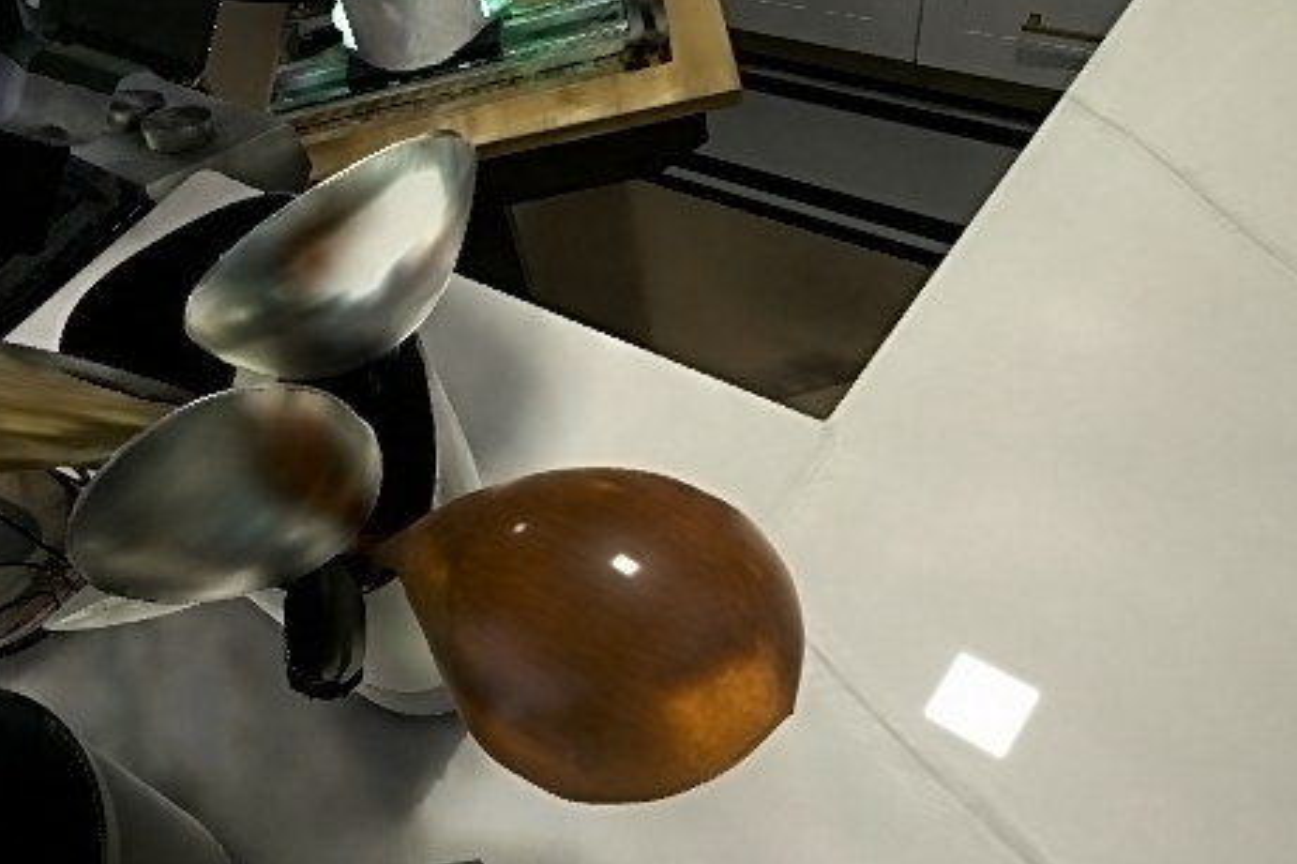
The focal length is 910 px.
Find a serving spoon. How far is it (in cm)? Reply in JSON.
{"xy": [254, 491], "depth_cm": 18.0}
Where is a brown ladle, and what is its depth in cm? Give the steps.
Pixel: (524, 612)
Endpoints: (502, 484), (725, 773)
Size in pixels = √((725 - 502)² + (773 - 484)²) = 365 px
Real size ≈ 7.5 cm
Distance = focal length · real size / size in pixels = 910 · 7.5 / 365 = 18.7 cm
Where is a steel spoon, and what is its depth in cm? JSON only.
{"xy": [409, 198], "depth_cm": 18.4}
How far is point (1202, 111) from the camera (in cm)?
46.3
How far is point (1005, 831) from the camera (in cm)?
31.2
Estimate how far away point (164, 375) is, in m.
0.401
